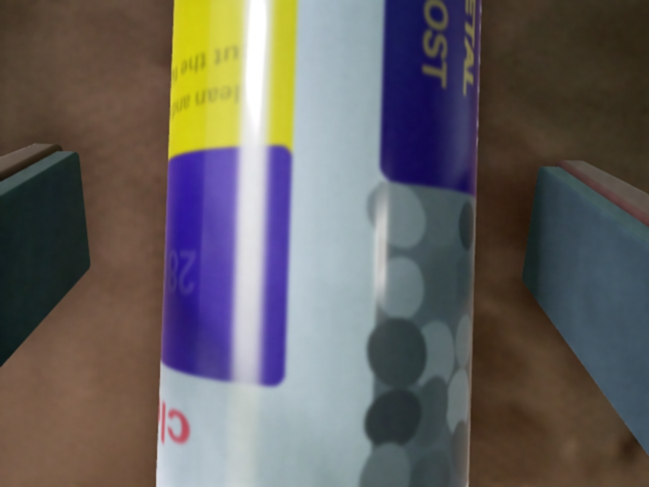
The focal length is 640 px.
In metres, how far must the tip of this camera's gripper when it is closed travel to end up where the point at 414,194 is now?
0.034

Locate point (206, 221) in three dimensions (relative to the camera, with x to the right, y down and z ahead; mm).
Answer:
(-15, -3, 82)

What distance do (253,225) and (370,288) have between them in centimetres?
1.6

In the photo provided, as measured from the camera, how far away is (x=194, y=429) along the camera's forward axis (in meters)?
0.082

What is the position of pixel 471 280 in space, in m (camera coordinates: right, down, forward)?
(0.021, 0.005, 0.091)

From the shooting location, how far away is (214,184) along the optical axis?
0.266 feet

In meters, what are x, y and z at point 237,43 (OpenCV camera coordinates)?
(-0.011, -0.025, 0.080)

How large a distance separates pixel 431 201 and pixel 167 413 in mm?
46

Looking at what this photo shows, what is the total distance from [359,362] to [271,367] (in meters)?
0.011

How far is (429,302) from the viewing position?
8.1 cm

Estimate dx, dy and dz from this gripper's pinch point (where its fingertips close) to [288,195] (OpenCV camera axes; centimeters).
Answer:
(-0.2, 0.2, -3.4)

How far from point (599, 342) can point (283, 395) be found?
38 mm

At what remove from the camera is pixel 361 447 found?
0.252 feet

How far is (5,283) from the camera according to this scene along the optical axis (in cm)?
7.6

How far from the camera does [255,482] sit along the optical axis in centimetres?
7.7

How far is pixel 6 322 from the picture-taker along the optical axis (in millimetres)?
76

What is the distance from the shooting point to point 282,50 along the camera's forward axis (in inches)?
3.06

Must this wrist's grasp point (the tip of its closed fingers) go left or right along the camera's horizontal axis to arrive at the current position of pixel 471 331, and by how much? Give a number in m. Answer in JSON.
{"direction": "right", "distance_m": 0.024}

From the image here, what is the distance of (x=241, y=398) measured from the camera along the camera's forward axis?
78 millimetres

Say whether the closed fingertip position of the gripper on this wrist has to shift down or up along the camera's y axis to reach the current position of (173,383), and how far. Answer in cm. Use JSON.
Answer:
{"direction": "down", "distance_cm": 2.6}

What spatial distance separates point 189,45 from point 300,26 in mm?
18

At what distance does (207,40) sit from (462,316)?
5.0 cm
